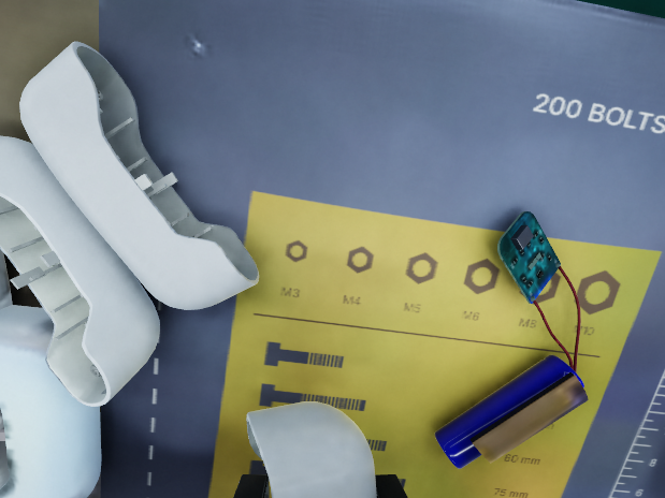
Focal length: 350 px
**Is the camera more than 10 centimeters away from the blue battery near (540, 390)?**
yes

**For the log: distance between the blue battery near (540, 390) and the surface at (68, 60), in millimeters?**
Around 215 millimeters.

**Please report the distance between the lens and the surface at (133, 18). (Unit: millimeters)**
123 millimeters or so.

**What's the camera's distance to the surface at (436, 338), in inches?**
6.5 inches or so.

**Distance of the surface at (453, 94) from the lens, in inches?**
5.6 inches or so.

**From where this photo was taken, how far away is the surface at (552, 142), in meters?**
Depth: 0.152 meters.

